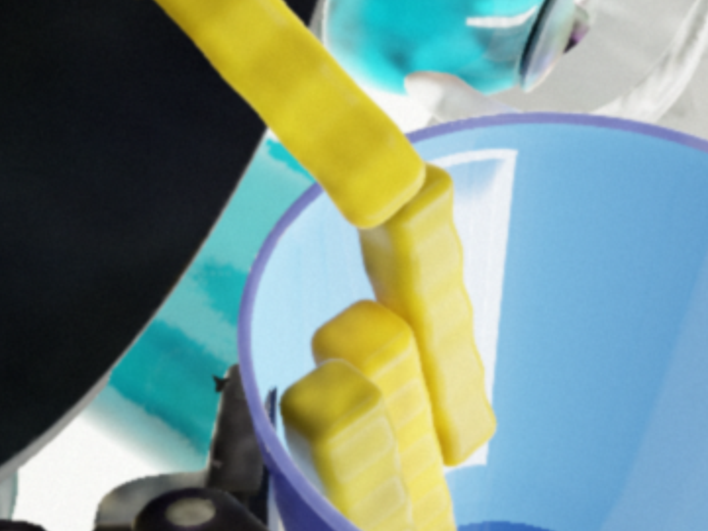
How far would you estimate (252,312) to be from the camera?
139mm

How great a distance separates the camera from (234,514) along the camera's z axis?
0.119 meters

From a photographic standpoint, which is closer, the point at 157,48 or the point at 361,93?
the point at 361,93

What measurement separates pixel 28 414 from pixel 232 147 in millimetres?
55

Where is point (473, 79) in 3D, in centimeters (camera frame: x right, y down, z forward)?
(4.5, -7.0, 45.4)

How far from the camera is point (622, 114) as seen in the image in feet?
1.434

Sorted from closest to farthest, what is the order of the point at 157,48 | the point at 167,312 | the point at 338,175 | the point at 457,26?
the point at 338,175 < the point at 157,48 < the point at 167,312 < the point at 457,26

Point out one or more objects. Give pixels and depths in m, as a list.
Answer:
- yellow fry [338,136]: 0.133 m

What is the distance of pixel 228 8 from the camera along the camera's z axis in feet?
0.423

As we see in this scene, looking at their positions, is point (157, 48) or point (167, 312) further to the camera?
point (167, 312)

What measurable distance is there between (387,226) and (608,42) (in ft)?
4.391

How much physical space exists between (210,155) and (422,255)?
55 mm

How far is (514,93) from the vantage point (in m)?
1.360

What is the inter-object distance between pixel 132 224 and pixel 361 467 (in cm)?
6.5

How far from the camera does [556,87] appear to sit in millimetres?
1381

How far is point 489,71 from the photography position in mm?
451

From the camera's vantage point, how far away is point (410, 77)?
0.453 meters

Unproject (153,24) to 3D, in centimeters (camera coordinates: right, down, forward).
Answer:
(-3.3, -4.0, 19.8)
